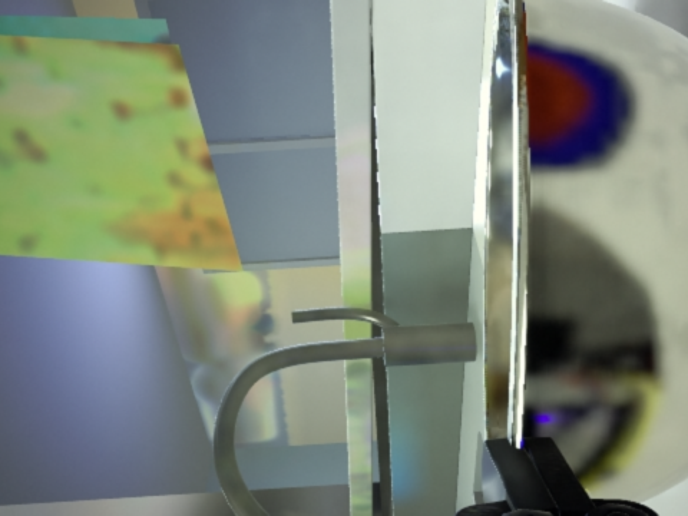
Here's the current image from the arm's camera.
The distance between the lens and point (644, 336) is 0.157 m.
distance from point (549, 490) to the steel bowl seen at (660, 330) is roughly 0.050 m
Ranking the steel bowl seen at (660, 330) and point (549, 490) by depth, the farther comes out as the steel bowl seen at (660, 330).
